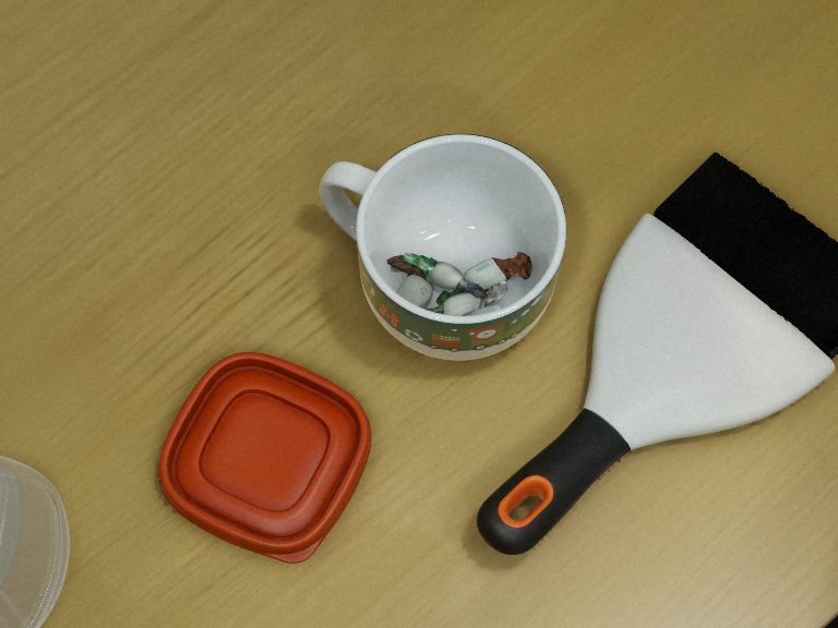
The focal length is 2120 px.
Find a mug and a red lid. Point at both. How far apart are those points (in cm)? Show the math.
Mug: pixel (455, 202), depth ≈ 129.9 cm
Red lid: pixel (277, 468), depth ≈ 124.4 cm
Gap in the image plane ≈ 19.0 cm
Depth gap = 129.9 - 124.4 = 5.5 cm
Straight-line distance = √(gap in the image plane² + depth gap²) = √(19.0² + 5.5²) = 19.8 cm
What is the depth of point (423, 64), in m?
1.361
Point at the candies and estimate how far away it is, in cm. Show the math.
Pixel: (492, 272)
Edge pixels: (467, 279), (531, 263)
Apparent span = √((531 - 467)² + (279 - 263)²) = 66 px
Physical span ≈ 4.0 cm
Distance = focal length × physical span / apparent span = 2120 × 4.0 / 66 = 128.5 cm
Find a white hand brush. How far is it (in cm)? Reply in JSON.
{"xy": [685, 363], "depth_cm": 124.9}
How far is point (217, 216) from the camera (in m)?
1.316
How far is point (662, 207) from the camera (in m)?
1.285
